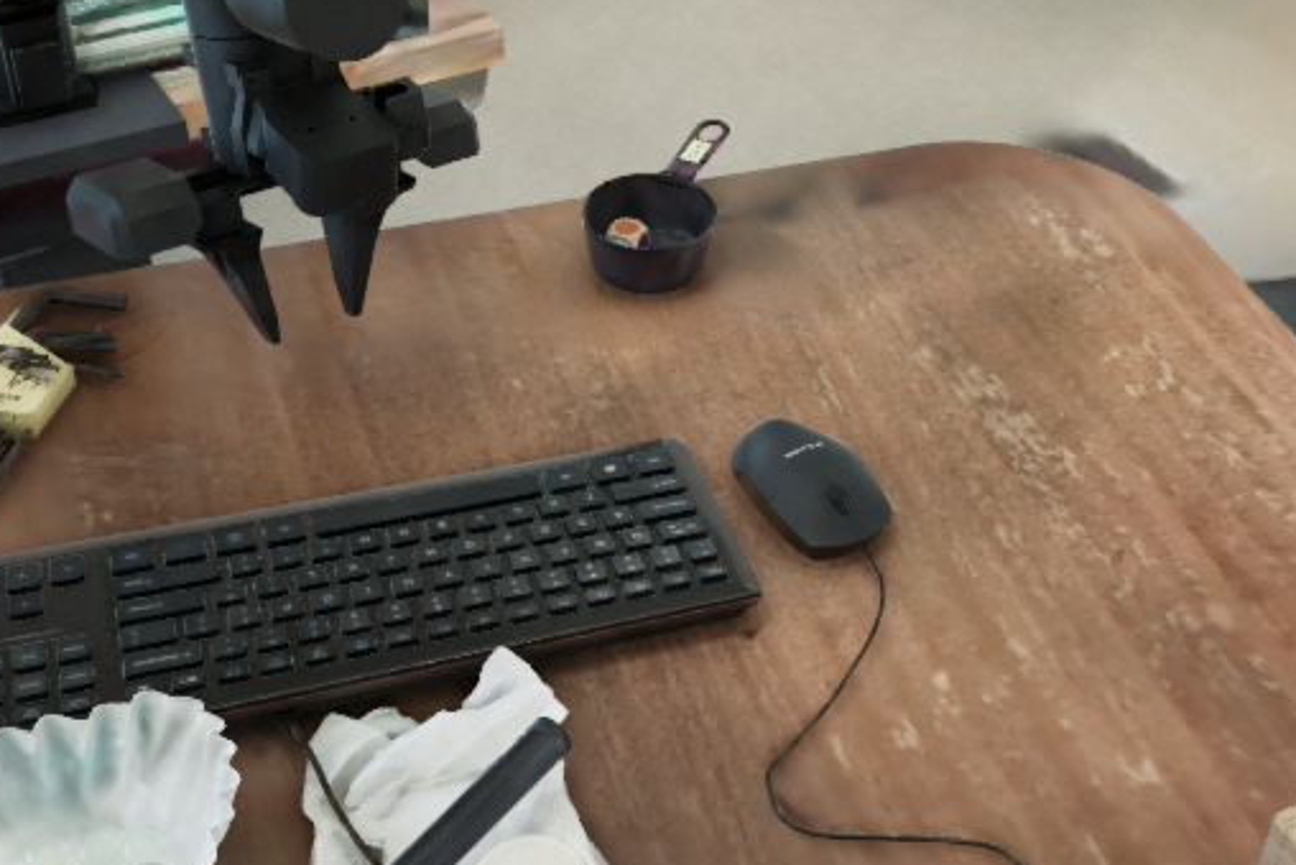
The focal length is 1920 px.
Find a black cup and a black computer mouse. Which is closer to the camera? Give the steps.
Black cup: at (674, 251), depth ~ 113.9 cm
Black computer mouse: at (845, 509), depth ~ 100.2 cm
Depths: 100.2 < 113.9
Answer: black computer mouse
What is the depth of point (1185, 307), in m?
1.21
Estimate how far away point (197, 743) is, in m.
0.83
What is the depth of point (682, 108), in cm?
276.1
